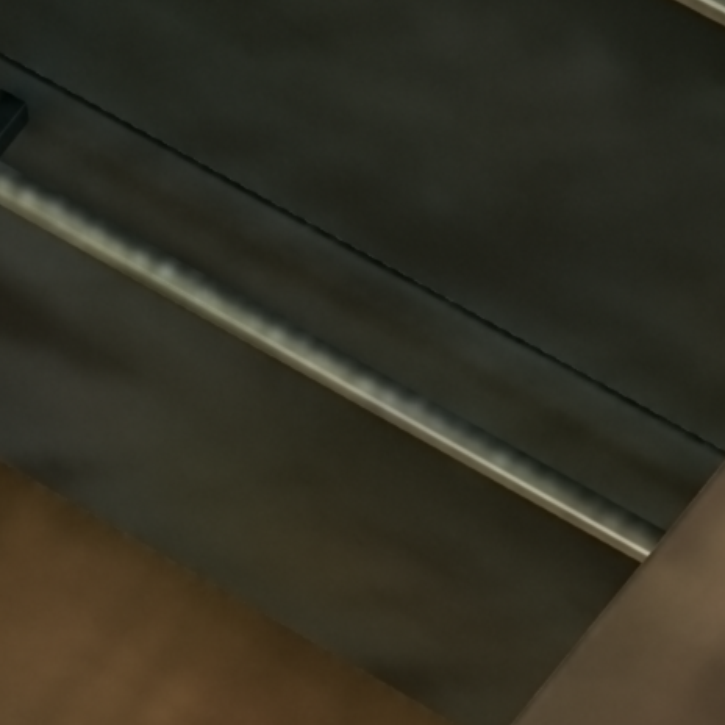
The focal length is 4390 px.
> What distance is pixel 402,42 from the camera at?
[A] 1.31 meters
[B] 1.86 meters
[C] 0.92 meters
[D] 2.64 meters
[A] 1.31 meters
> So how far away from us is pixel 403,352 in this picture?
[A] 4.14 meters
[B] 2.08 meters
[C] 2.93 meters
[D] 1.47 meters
[D] 1.47 meters
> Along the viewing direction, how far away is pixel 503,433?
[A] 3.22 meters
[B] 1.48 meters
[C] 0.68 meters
[B] 1.48 meters
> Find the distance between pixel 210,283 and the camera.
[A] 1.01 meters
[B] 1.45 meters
[B] 1.45 meters
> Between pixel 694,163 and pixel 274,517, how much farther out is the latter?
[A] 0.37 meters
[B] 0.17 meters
[A] 0.37 meters
